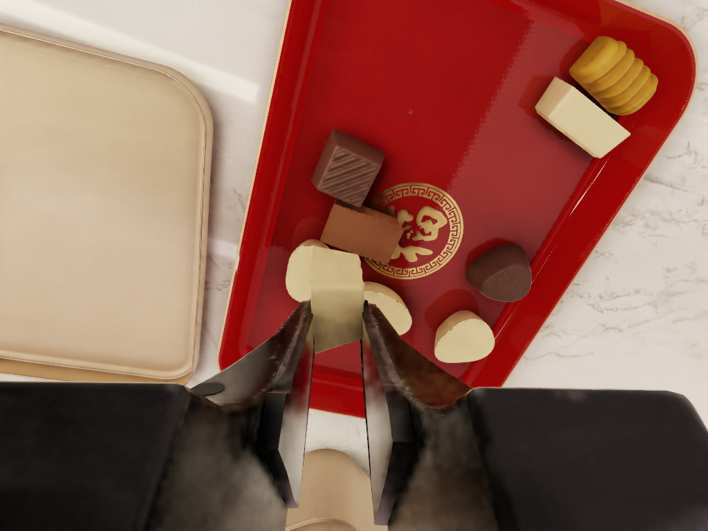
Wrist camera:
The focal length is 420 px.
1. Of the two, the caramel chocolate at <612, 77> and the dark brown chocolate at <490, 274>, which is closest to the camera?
Looks like the caramel chocolate.
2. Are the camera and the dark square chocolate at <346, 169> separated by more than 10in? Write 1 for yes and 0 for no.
0
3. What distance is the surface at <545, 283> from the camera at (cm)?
Approximately 23.2cm.
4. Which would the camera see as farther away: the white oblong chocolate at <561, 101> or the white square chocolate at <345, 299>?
The white oblong chocolate is further.
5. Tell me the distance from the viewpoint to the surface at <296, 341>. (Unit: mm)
The depth is 107mm.
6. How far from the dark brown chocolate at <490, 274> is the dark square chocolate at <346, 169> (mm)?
Approximately 94mm.
